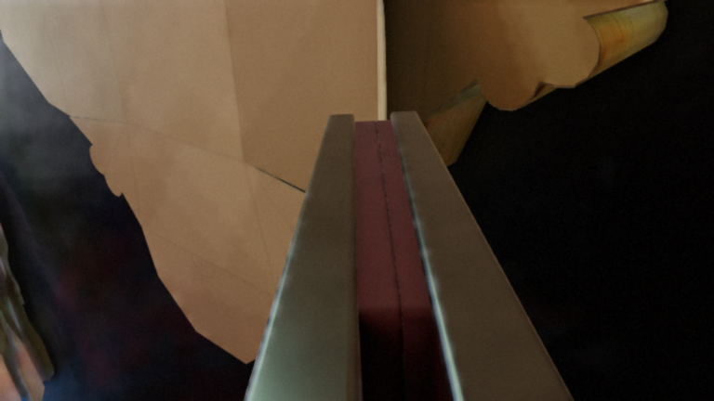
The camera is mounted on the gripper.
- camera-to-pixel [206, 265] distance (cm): 30
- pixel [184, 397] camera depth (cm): 46
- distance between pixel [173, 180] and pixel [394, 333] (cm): 27
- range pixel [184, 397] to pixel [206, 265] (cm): 22
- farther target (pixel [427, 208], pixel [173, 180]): pixel [173, 180]
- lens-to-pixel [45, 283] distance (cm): 57
